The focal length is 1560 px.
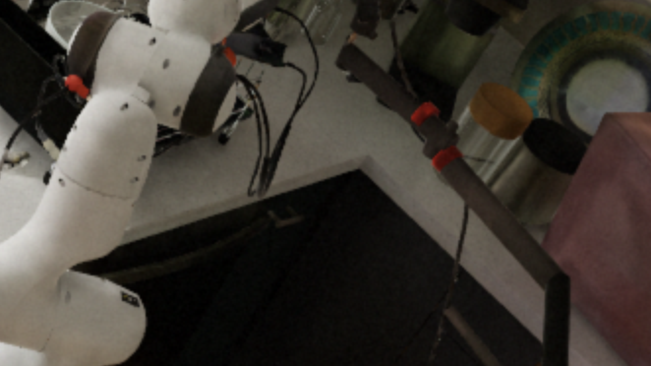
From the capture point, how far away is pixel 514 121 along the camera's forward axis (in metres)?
3.021

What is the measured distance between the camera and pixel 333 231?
10.558 ft

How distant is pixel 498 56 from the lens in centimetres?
357.4

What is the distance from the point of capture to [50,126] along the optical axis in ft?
8.108

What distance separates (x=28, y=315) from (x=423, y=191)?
1305 millimetres

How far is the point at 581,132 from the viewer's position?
3.340 meters

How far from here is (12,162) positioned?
8.246 ft

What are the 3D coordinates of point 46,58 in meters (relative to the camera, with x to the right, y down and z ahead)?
(-0.453, -0.203, 2.512)

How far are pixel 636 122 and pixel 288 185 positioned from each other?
0.659 metres

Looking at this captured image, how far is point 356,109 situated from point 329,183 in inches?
7.05

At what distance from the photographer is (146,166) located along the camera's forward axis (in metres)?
1.881

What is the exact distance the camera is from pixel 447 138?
229.3 centimetres

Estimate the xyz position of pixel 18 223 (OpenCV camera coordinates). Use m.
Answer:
(-0.479, 0.063, 2.412)

